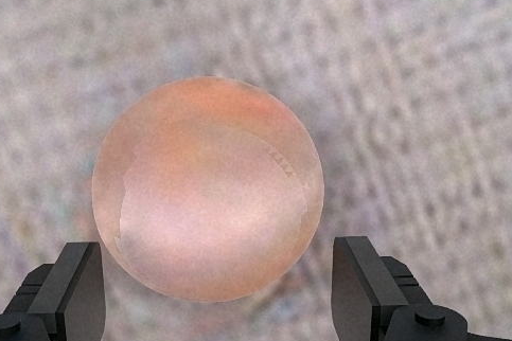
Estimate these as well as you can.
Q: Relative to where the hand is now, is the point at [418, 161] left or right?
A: right
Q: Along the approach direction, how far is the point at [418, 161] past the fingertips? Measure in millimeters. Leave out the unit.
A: 80
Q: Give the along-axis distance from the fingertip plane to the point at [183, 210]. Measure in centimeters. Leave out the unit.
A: 1.0
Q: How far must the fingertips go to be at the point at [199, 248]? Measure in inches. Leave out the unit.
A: 0.4
